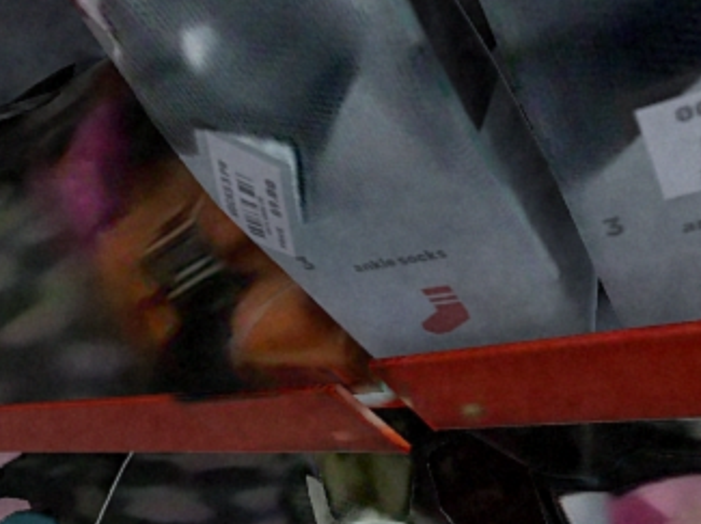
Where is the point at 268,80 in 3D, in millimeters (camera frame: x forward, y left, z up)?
(138, 18, 44)

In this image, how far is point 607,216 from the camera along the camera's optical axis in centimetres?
12.4

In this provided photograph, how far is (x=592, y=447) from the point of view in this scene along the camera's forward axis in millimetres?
381

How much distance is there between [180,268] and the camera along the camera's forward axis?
35.1cm

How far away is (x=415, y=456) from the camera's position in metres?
0.47

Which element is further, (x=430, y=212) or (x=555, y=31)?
(x=430, y=212)

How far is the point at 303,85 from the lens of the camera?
5.27 inches

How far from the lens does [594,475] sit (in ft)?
1.17

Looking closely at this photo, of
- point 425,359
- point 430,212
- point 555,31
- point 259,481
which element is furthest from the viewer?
point 259,481

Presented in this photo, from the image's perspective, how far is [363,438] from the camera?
0.24 m

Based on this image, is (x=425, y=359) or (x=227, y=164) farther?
(x=425, y=359)

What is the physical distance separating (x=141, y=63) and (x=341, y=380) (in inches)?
5.69

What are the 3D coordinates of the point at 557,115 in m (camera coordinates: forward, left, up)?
(0.109, -0.045, 0.032)

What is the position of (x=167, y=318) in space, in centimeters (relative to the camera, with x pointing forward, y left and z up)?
(33.7, 9.6, -3.1)

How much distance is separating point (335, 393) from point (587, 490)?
9.95 inches

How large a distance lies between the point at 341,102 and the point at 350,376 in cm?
13.8

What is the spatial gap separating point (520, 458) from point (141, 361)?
0.27 m

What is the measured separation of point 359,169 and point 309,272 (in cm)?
5.6

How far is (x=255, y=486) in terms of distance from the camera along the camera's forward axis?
2.076ft

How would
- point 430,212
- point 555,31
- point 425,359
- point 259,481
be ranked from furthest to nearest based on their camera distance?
point 259,481 → point 425,359 → point 430,212 → point 555,31

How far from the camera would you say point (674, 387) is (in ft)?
0.51

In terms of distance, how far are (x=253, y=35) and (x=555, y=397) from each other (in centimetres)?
14.6

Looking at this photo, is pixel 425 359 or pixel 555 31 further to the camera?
pixel 425 359
